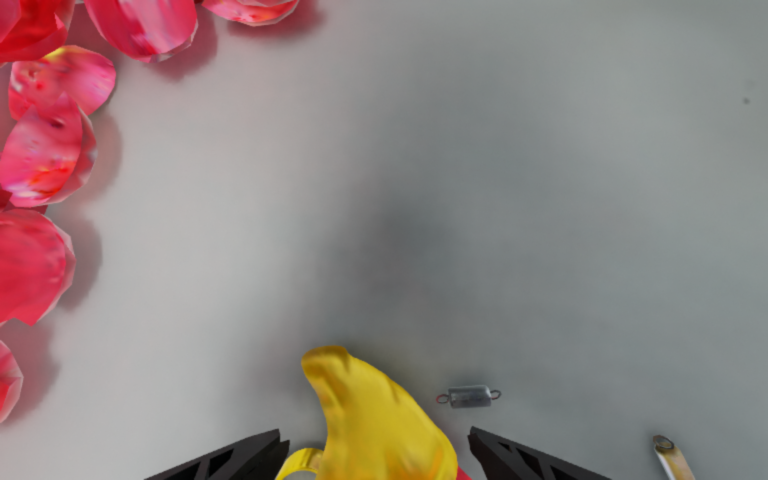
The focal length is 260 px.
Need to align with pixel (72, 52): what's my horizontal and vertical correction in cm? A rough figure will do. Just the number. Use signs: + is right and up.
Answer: -14, 15
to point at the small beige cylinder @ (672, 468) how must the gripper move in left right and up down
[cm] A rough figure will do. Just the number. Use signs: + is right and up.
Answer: 11, -2
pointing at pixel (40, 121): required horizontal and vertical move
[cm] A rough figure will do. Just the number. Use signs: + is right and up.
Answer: -15, 12
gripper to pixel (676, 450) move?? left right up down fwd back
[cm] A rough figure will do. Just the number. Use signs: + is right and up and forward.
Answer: 11, -1, 1
